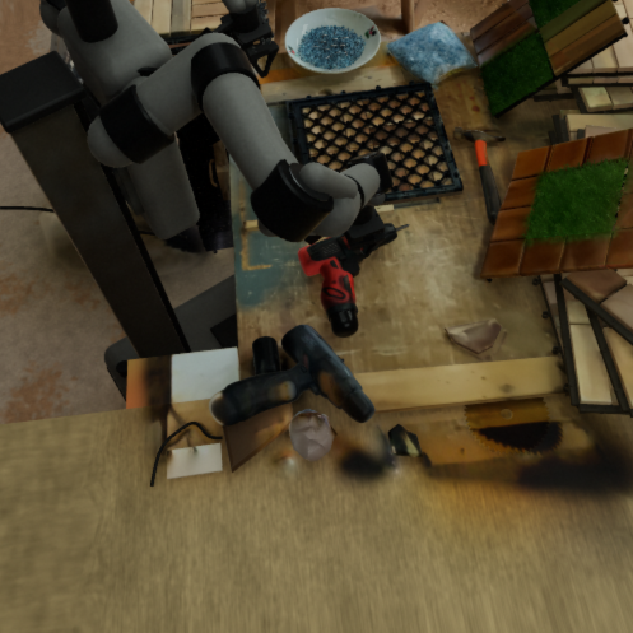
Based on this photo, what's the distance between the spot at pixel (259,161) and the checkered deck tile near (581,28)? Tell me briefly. Around 92.2 cm, point to point.
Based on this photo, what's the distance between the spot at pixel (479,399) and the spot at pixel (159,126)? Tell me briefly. Around 67.9 cm, point to point.
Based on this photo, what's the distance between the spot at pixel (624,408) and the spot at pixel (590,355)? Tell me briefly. Around 10.8 cm, point to point.
